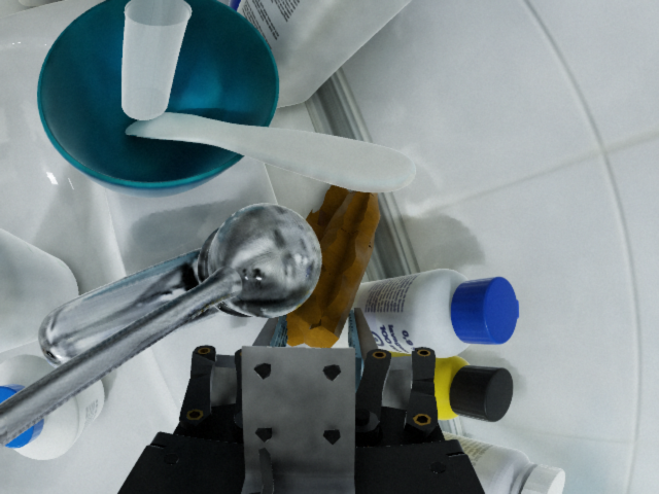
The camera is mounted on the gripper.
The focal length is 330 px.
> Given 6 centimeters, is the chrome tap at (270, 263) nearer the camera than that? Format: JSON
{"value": false}
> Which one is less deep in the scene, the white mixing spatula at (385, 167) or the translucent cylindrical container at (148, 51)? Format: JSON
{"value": "white mixing spatula"}
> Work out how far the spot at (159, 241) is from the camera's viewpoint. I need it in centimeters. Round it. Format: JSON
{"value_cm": 19}
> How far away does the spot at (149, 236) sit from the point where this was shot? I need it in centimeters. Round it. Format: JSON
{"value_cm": 19}
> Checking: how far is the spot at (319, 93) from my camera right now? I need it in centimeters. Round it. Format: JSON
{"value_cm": 29}
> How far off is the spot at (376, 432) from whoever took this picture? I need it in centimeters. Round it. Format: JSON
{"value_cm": 9}
